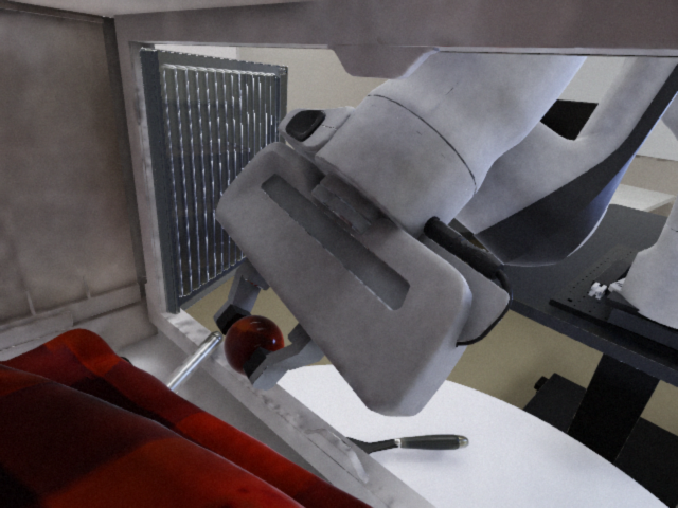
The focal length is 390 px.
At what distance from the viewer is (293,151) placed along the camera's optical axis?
0.842ft

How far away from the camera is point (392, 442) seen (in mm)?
578

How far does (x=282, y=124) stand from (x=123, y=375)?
19.2cm

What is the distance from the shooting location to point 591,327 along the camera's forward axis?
682 mm

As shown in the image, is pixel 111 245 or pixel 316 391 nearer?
pixel 111 245

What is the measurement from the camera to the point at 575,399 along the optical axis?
4.703 feet

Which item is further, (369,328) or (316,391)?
(316,391)

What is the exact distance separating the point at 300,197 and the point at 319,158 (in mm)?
39

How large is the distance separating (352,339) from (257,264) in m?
0.086

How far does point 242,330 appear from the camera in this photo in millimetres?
237

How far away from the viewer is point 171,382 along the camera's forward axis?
0.841ft

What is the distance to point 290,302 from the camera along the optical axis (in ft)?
0.717

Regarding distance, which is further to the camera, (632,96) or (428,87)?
(632,96)

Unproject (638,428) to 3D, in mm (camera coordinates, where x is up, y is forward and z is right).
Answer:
(-588, 1331, 1010)

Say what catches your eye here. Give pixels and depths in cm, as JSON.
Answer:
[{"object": "black spoon", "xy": [445, 440], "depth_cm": 57.7}, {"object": "toy tomato", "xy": [238, 350], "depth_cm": 23.2}]

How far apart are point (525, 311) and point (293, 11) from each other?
71.9 centimetres

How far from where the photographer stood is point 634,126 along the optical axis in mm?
271

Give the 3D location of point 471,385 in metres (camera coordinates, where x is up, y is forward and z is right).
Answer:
(-0.600, 1.794, 0.605)
